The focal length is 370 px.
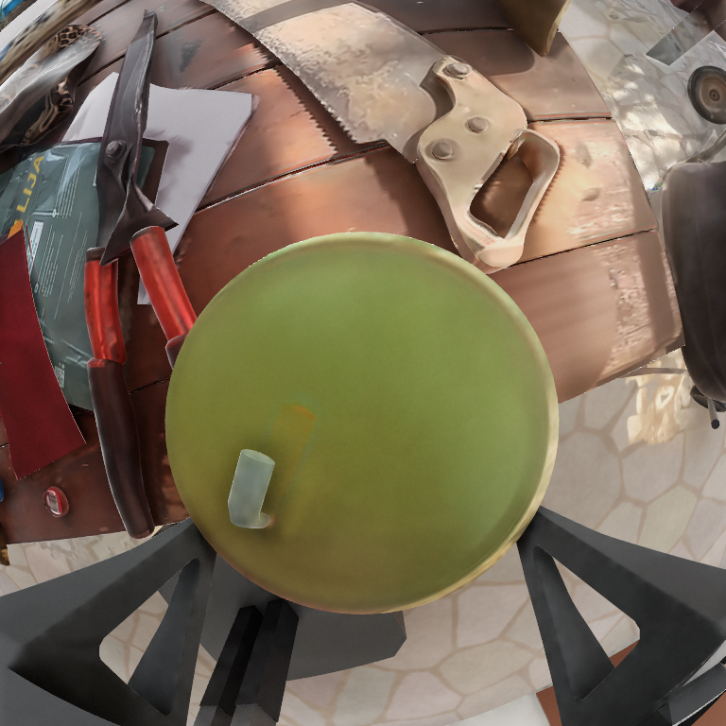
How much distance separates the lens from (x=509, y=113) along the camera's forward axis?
20.3 cm

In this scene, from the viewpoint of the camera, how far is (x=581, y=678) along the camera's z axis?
0.058 m

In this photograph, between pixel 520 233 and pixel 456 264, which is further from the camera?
pixel 520 233

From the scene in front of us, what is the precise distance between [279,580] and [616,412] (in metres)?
1.351

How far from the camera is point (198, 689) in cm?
112.1

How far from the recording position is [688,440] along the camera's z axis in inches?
43.10

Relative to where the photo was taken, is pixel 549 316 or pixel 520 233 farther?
pixel 549 316

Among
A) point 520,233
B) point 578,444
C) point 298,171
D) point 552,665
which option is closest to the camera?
point 552,665

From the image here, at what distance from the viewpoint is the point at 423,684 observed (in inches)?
44.00

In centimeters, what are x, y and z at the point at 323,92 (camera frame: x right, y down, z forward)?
(-2.7, -19.0, 21.1)

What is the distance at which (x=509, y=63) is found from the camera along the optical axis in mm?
227

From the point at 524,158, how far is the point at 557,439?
0.232 m

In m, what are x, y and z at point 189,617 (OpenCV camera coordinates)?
(-0.047, 0.069, 0.077)

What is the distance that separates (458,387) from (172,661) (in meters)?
0.104

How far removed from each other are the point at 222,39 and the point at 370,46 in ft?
0.453

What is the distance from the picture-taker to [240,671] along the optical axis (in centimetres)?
59.5

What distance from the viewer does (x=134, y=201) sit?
0.618 feet
